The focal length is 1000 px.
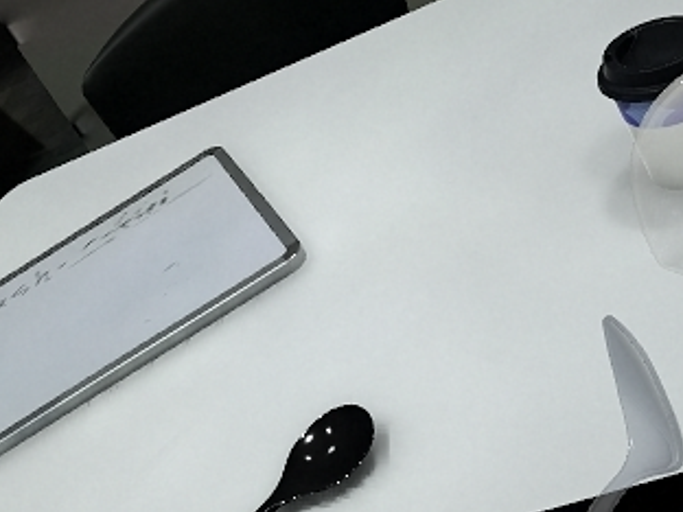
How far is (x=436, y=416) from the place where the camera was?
67.2cm

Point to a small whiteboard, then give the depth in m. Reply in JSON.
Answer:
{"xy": [139, 246], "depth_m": 0.993}

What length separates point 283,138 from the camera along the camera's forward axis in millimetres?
1063

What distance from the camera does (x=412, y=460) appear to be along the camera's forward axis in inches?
25.61

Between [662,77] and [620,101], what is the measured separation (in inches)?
1.46

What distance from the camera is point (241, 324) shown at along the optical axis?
839mm

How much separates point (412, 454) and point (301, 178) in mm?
398

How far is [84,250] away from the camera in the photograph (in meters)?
1.035

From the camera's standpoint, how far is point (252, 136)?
1.097 metres

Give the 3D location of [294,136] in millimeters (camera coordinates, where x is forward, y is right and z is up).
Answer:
(1056, -50, 126)

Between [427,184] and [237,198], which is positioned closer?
[427,184]

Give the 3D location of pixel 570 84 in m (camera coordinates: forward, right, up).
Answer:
(0.914, 0.199, 0.151)

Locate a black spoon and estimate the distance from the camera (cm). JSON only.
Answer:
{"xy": [349, 425], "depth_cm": 68.1}

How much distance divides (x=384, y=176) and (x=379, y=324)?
0.202 metres

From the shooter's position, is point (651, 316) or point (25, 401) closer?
point (651, 316)

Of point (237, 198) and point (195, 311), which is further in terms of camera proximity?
point (237, 198)

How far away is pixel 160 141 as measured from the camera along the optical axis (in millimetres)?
1191

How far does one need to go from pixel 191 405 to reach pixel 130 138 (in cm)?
54.5

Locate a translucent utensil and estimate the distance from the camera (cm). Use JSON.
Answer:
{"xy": [644, 427], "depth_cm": 43.5}

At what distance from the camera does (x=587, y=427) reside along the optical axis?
0.618 metres
